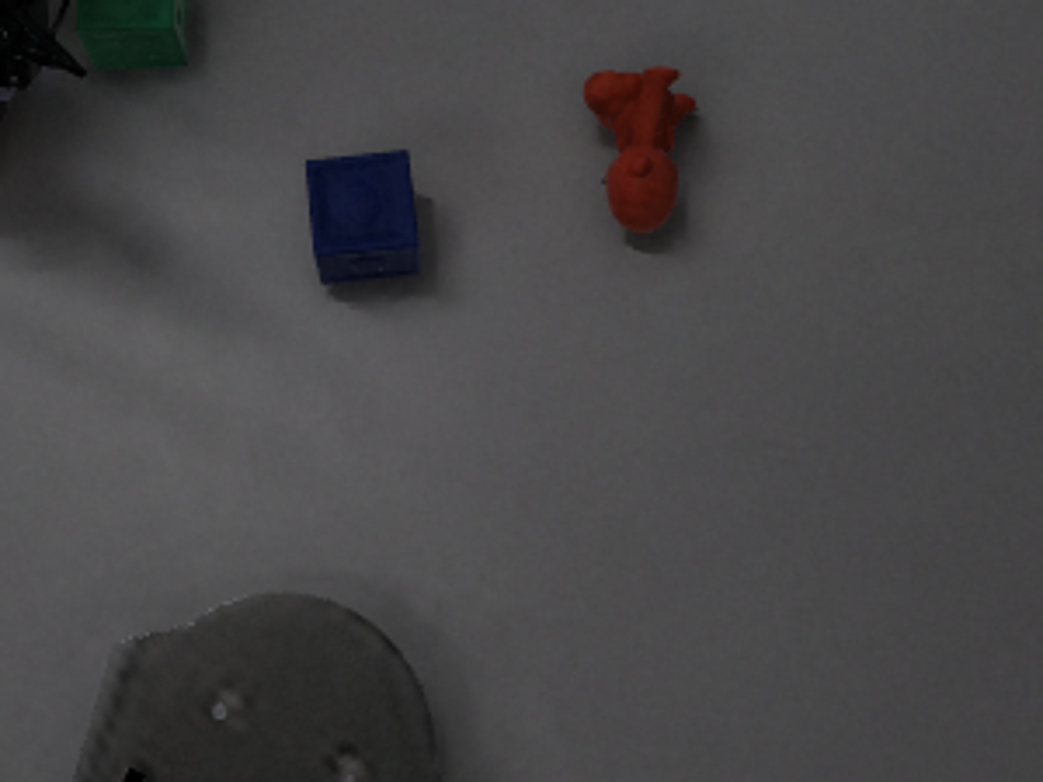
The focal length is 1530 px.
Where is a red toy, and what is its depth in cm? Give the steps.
Position in the image: (648, 185)
Edge pixels: (637, 73), (649, 232)
Apparent size = sqrt((649 - 637)^2 + (232 - 73)^2) = 159 px
Real size ≈ 8.4 cm
Depth = focal length * real size / apparent size = 1530 * 8.4 / 159 = 80.8 cm
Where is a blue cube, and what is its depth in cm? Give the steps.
Position in the image: (356, 203)
Edge pixels: (309, 223), (413, 211)
Apparent size = sqrt((413 - 309)^2 + (223 - 211)^2) = 105 px
Real size ≈ 5.4 cm
Depth = focal length * real size / apparent size = 1530 * 5.4 / 105 = 78.7 cm
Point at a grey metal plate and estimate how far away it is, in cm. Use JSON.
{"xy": [297, 780], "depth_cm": 73.3}
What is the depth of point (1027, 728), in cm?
73.4
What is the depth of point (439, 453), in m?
0.799
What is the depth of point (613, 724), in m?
0.748
